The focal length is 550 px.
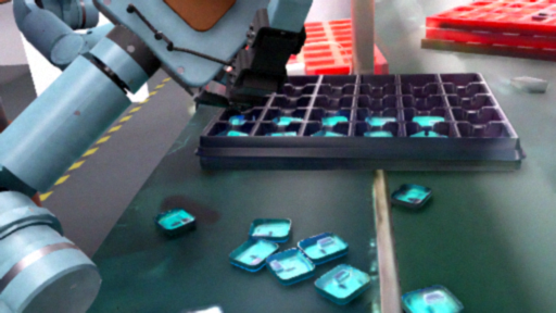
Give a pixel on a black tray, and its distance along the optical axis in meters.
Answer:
(418,94), 0.918 meters

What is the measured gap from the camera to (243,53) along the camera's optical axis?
36.7 cm

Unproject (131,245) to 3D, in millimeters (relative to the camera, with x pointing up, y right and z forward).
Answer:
(-98, -161, 610)

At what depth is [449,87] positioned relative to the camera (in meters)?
0.907

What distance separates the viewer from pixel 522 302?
0.475m

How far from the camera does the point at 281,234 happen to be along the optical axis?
0.601m

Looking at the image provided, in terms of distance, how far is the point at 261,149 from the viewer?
0.747m

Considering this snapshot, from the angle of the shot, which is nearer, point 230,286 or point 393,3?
point 230,286

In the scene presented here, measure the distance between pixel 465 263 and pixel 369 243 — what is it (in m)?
0.095

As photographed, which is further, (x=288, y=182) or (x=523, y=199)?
(x=288, y=182)

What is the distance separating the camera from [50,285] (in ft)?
1.024

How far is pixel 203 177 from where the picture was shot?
0.754 m

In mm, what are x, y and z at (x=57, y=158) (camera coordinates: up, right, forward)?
(-1, -146, 366)

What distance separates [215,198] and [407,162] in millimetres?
253

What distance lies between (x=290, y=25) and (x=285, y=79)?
0.048m

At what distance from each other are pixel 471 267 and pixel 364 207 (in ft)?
0.502

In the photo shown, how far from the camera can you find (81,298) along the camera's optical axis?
346 mm

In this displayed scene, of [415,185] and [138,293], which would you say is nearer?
[138,293]
